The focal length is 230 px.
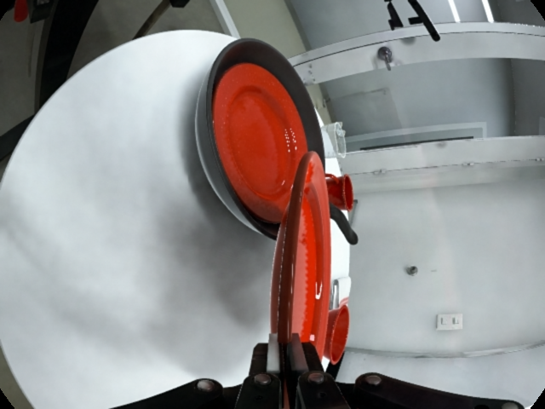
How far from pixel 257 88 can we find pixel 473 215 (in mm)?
1486

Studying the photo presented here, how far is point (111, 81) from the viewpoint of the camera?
159mm

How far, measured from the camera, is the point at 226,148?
0.851 feet

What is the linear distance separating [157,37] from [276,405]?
329 millimetres

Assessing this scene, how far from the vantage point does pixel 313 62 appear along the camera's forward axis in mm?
1269

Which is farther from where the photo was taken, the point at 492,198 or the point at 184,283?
the point at 492,198

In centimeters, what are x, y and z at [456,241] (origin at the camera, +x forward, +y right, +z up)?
(97.0, 103.2, -20.8)

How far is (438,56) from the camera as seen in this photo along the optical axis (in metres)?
0.888

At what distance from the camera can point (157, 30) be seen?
872 millimetres

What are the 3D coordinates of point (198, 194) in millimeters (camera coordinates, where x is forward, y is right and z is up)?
(255, -86, 11)

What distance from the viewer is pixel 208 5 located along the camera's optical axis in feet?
3.862

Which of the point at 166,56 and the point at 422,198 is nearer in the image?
the point at 166,56

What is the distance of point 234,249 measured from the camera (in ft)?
0.984

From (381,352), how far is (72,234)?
1020 mm

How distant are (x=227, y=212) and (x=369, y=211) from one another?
142.5cm

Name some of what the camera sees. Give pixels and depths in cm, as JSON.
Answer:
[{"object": "black frying pan", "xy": [298, 95], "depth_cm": 41.1}]

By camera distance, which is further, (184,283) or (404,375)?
(404,375)

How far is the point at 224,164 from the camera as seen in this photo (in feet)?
0.819
